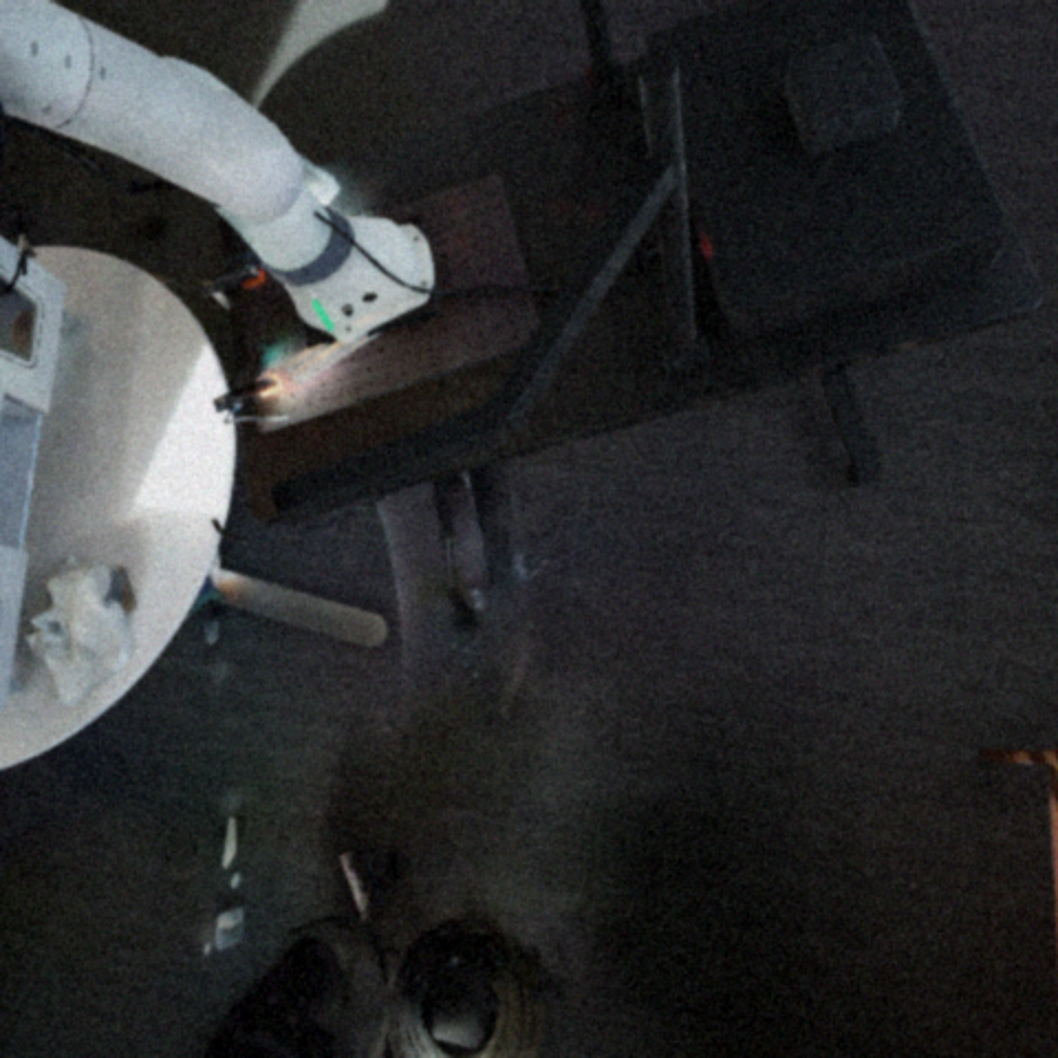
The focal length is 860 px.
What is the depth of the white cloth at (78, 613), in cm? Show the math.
Real size ≈ 23.0 cm
Edge pixels: (69, 558), (91, 689)
Size in pixels = √((91 − 69)² + (689 − 558)²) = 133 px
Distance = focal length × real size ÷ size in pixels = 860 × 23.0 ÷ 133 = 148.7 cm
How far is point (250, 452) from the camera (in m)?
1.323
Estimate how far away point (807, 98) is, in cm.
112.5
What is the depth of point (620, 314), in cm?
125.4
